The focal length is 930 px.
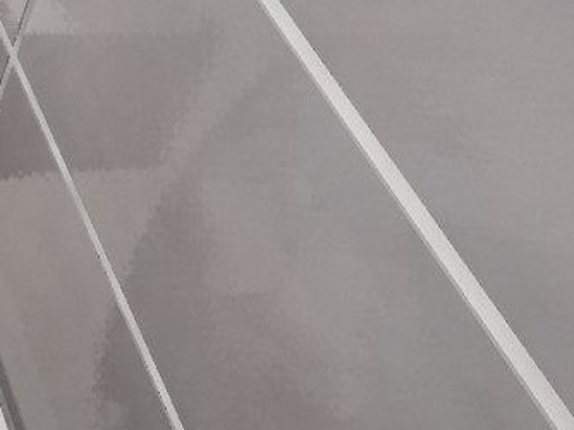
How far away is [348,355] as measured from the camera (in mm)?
187

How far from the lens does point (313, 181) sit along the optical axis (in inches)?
7.48

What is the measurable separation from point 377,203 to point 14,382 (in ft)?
0.65

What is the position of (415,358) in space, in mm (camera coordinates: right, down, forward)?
(23, 26, 173)

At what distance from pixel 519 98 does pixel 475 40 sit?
1.3cm

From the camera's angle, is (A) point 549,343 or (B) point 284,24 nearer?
(A) point 549,343

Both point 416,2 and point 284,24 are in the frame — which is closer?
point 416,2

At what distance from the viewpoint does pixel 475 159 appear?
158mm

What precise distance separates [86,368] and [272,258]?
0.10 metres

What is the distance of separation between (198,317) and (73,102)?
0.08 metres

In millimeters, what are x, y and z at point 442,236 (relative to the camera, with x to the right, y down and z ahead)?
(27, 4, 166)

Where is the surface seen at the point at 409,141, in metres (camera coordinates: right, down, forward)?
(0.022, -0.013, 0.169)

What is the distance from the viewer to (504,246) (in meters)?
0.15

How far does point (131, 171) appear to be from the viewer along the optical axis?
0.25 meters

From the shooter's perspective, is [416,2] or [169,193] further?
[169,193]

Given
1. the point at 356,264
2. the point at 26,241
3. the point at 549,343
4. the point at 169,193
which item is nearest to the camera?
the point at 549,343

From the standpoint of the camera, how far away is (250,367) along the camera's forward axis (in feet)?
0.70

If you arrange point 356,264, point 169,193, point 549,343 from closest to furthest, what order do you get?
point 549,343 → point 356,264 → point 169,193

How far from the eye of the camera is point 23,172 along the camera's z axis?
30.5cm

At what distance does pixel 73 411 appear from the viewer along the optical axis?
29.0cm

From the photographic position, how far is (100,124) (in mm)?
259

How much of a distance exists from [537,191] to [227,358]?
9.6 cm

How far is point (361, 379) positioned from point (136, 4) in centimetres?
11.4
